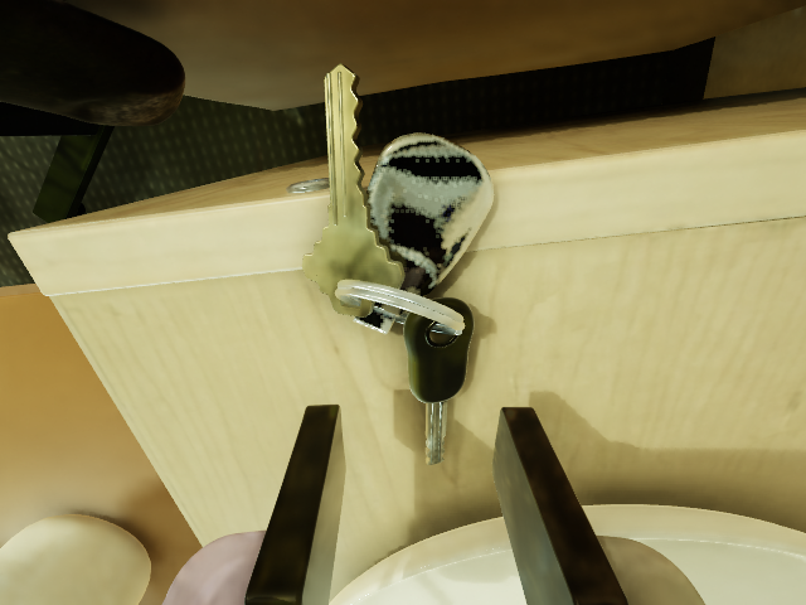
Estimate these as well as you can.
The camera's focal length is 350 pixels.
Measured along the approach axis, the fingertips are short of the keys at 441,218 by 1.9 cm.
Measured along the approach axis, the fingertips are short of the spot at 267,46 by 24.8 cm.
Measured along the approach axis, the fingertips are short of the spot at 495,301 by 2.4 cm.
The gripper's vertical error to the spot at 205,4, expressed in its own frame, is 11.7 cm up.
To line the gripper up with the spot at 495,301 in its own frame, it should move 2.0 cm right and 2.2 cm up.
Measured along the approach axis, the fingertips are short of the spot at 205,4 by 15.8 cm.
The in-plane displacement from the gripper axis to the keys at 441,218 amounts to 0.4 cm right and 4.5 cm up.
